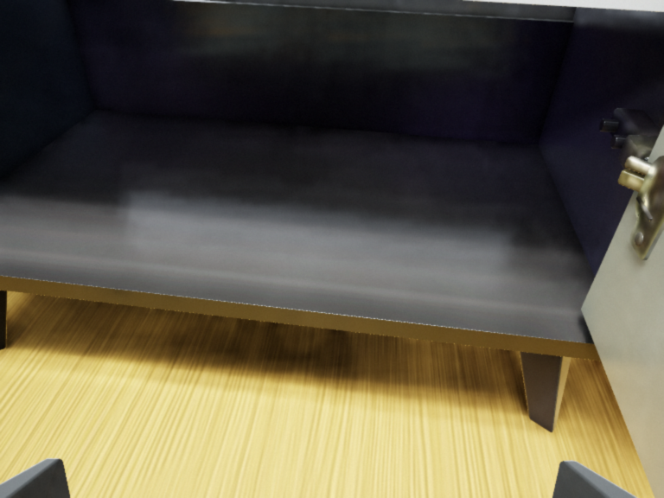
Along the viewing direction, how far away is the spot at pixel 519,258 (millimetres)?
Looks like 386 mm.
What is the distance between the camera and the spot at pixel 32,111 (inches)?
Looks like 19.4 in.
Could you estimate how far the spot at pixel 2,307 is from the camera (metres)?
0.427 m from the camera.
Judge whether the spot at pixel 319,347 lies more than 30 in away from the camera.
no
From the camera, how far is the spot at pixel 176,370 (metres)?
The depth is 0.448 m.
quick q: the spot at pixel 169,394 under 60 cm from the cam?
yes
